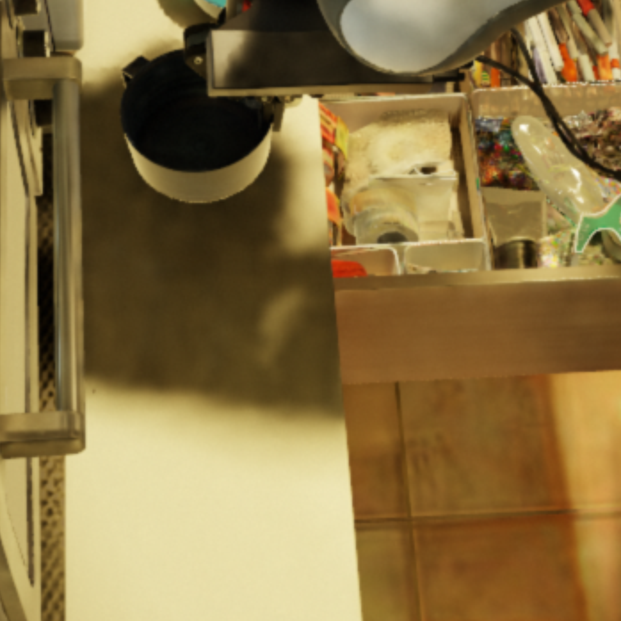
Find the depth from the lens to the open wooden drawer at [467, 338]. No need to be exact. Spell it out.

One hundred forty-two centimetres.

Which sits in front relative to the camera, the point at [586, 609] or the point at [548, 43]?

The point at [548, 43].

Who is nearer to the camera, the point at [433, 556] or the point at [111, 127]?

The point at [111, 127].

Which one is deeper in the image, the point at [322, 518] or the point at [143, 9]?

The point at [143, 9].

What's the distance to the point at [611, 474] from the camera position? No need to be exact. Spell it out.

Two hundred twenty-two centimetres.

